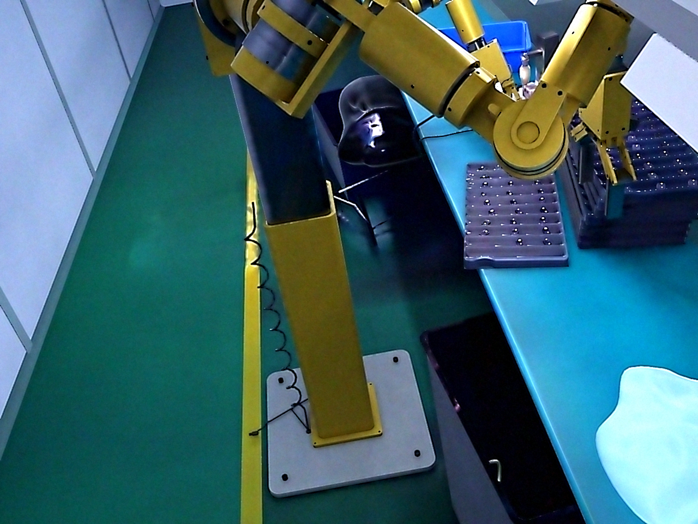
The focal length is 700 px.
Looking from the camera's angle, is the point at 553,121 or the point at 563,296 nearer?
the point at 553,121

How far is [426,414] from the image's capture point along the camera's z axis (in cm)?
200.3

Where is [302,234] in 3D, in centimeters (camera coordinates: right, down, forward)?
(-10.2, -5.9, 153.3)

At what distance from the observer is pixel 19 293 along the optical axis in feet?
8.075

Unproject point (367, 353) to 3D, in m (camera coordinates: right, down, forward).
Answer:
(0.060, 0.292, 2.232)

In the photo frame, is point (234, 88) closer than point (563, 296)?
No

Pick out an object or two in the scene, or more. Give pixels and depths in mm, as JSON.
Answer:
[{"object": "slotted component tray", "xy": [530, 233], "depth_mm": 1355}, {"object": "stacked tray", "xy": [666, 216], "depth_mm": 1227}]

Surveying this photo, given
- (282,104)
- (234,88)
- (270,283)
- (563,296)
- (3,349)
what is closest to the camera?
(282,104)

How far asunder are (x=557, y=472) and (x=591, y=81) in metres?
0.756

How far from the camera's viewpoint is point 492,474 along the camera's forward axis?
1151mm

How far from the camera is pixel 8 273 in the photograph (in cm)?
240.9

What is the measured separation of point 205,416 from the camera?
211.8 centimetres

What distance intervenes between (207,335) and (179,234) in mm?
695

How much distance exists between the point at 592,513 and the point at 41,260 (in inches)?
92.80

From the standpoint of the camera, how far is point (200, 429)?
207.9cm

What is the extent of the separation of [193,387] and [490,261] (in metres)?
1.256

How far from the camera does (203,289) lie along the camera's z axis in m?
2.629

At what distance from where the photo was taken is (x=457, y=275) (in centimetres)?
248.3
